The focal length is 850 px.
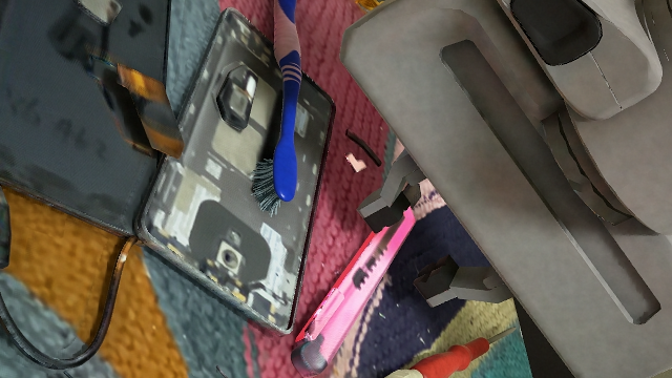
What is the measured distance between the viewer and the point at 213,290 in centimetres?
33.1

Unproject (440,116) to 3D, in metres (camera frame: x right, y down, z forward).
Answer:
(0.043, -0.030, 0.349)

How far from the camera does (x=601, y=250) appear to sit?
0.351 m

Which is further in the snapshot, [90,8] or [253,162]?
[253,162]

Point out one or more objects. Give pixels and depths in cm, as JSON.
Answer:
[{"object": "pink utility knife", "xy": [378, 259], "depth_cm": 41.7}, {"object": "red screwdriver", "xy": [459, 359], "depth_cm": 42.3}, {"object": "dark cable", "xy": [77, 361], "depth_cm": 27.6}]

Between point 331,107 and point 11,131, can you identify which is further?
point 331,107

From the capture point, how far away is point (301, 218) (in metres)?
0.391

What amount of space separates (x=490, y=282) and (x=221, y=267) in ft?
0.414

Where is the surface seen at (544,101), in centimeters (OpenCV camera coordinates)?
(7.8, -3.3, 31.9)

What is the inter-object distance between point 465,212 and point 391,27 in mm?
86

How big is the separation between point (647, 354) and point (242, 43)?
23.7 centimetres

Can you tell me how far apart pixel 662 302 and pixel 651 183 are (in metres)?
0.072

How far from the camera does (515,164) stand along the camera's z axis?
13.63 inches

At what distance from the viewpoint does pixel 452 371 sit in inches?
16.28

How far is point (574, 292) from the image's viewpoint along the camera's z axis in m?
0.362

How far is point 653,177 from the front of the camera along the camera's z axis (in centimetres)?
29.9

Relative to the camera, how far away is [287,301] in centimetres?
35.8

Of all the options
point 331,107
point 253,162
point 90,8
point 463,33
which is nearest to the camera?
point 463,33
